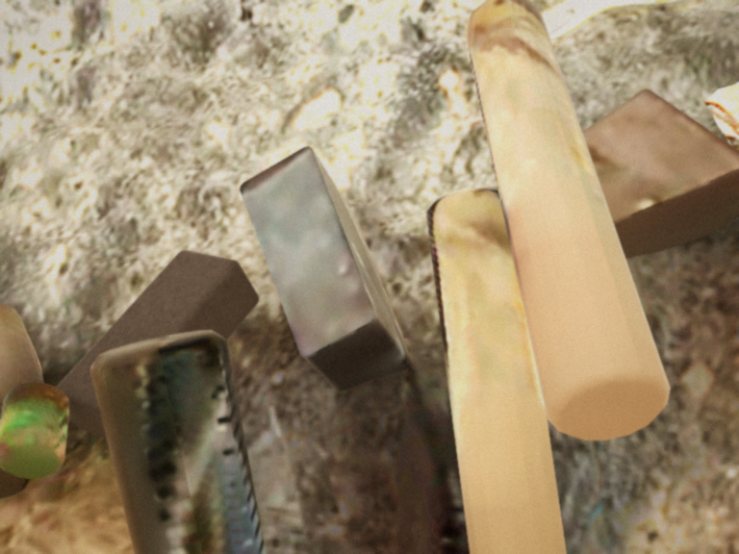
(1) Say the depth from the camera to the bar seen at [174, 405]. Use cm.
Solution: 41.3
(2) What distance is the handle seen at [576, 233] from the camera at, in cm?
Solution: 40.8
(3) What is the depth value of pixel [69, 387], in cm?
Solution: 50.1
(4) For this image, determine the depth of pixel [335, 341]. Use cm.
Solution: 43.6
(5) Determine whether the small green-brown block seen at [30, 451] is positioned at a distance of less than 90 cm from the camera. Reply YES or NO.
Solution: YES
